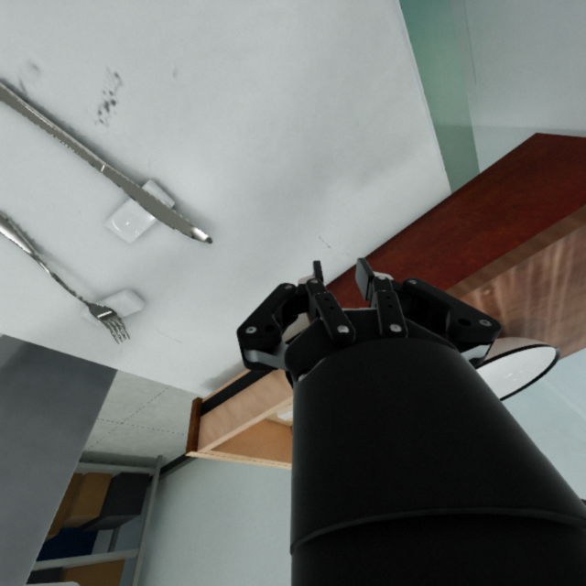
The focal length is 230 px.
> the depth at the silver fork at (102, 311), in inches?
12.1
> Say the depth of the silver knife at (86, 155). Give it in inches.
8.2
> Tell me the distance from the viewpoint to the spot at pixel (365, 285). Give it in inches.
6.9
